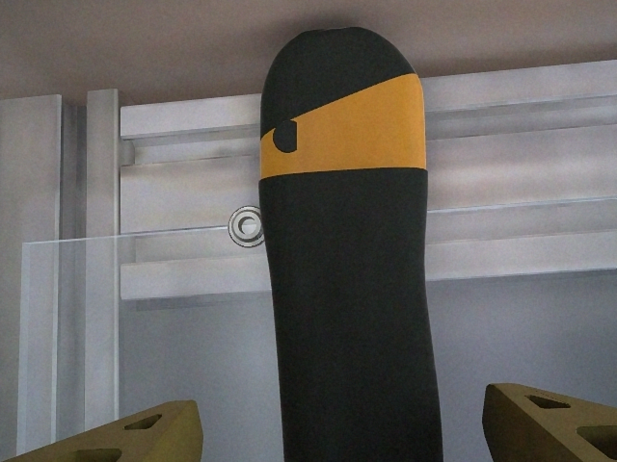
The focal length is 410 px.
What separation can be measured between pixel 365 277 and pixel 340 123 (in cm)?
3.5

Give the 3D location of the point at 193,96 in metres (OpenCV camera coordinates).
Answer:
(-0.038, -0.045, 0.137)

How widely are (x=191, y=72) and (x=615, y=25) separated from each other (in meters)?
0.120

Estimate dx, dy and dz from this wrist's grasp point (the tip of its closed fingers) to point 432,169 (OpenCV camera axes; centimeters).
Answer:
(2.9, -5.9, 2.5)

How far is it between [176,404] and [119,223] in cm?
6.1

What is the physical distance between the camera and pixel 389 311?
8.8 cm

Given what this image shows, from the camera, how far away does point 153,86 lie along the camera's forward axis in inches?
5.06

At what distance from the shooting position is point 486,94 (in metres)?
0.120

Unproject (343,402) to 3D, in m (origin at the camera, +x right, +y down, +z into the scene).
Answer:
(0.007, 0.036, 0.086)

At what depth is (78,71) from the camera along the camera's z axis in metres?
0.118

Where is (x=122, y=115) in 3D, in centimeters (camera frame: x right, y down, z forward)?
(-5.7, -3.5, 12.7)

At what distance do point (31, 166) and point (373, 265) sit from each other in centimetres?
10.9

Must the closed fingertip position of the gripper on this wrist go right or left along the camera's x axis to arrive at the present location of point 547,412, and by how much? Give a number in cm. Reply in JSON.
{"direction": "right", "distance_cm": 3.5}

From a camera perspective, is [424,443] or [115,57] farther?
[115,57]

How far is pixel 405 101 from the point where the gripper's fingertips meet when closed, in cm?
7.3

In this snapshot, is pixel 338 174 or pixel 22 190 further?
pixel 22 190

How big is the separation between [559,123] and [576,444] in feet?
0.321

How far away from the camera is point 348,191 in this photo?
0.301 feet

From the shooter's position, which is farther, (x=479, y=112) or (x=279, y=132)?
(x=479, y=112)

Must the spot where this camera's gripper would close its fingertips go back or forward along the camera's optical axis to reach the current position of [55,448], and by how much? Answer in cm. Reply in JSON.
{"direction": "back", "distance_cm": 2.2}

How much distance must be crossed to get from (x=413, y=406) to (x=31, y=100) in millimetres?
141

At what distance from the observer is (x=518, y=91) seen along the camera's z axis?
11.9 centimetres

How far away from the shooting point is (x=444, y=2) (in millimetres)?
99

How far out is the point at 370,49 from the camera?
0.317 feet

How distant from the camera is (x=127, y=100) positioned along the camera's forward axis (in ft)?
0.439
